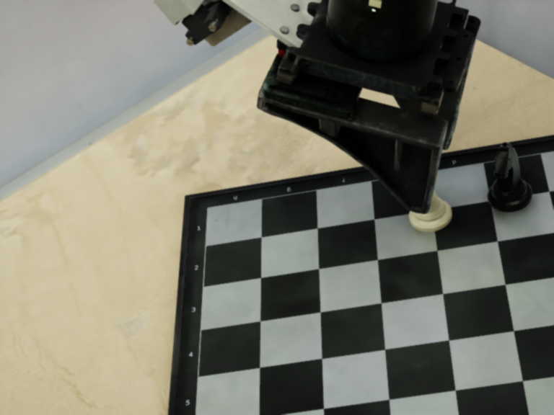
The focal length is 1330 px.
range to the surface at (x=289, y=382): 73.2 cm
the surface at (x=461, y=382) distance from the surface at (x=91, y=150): 37.4 cm
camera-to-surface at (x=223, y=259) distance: 81.7 cm
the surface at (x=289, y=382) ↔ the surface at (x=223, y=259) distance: 11.4 cm
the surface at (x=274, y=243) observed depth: 81.7 cm
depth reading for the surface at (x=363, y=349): 73.8 cm
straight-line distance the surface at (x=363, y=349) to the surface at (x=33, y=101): 36.1 cm
